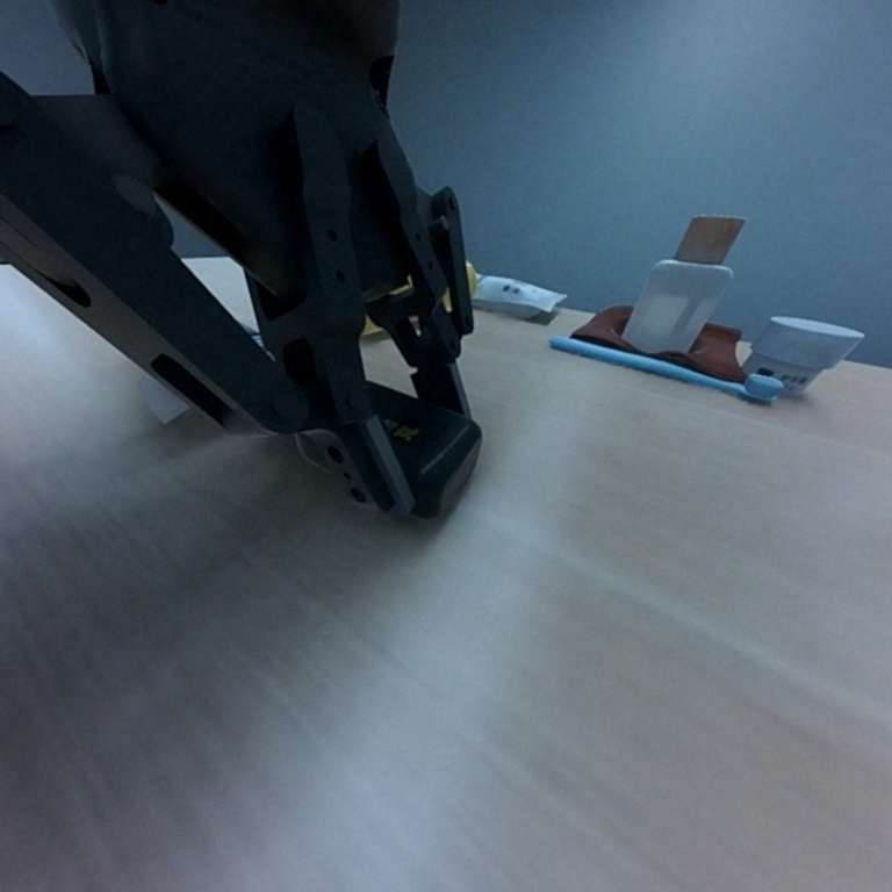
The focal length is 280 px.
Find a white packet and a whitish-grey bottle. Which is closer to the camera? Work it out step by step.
White packet: at (497, 300), depth: about 38.6 cm
Whitish-grey bottle: at (682, 287), depth: about 24.5 cm
Compare the depths: 24.5 < 38.6
Closer: whitish-grey bottle
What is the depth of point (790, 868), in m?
0.055
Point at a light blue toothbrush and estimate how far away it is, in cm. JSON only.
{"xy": [762, 383], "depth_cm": 21.2}
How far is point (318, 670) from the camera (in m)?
0.074
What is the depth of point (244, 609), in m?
0.083
